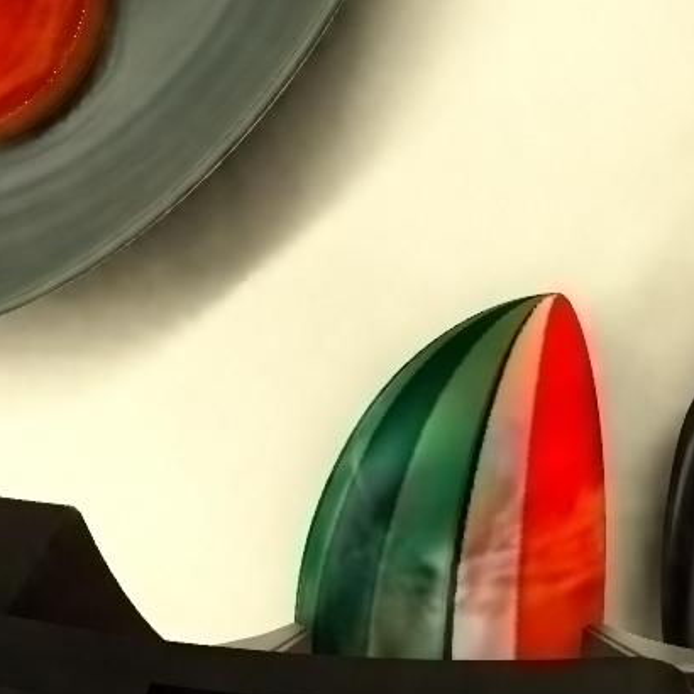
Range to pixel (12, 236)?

roughly 0.184m

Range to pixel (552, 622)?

roughly 0.128m

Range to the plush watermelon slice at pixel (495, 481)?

roughly 0.122m

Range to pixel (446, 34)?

roughly 0.175m

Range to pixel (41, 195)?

roughly 0.185m

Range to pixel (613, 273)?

roughly 0.174m

